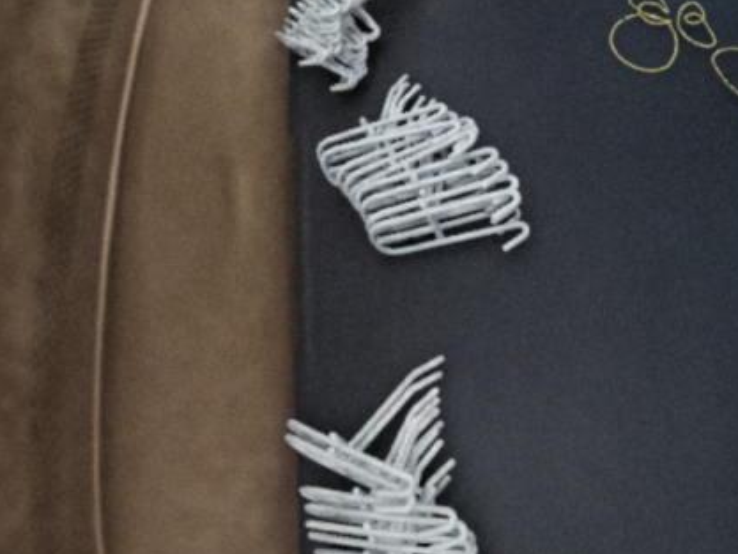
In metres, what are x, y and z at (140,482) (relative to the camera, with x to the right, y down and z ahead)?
(-0.077, 0.070, 0.167)

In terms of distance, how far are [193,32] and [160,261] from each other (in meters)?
0.123

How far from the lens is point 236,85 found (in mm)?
277

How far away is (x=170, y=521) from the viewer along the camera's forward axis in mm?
174

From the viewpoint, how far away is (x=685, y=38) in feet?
0.843

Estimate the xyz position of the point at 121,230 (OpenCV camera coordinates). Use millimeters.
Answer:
(-90, -16, 185)

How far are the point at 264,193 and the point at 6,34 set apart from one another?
0.557ft

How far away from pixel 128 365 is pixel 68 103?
9.4 centimetres

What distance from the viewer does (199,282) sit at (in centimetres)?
21.9

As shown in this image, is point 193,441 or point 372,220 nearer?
point 193,441

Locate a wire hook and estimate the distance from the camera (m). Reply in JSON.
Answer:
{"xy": [326, 526], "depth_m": 0.215}

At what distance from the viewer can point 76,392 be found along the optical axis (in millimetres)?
154

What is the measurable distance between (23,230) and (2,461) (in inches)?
2.58

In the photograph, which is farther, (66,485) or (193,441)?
(193,441)

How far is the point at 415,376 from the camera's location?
250 millimetres

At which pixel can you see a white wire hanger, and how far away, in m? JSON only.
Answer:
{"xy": [436, 211], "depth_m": 0.244}

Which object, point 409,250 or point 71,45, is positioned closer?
point 71,45

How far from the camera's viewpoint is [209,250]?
0.231 meters

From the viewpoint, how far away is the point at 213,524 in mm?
195
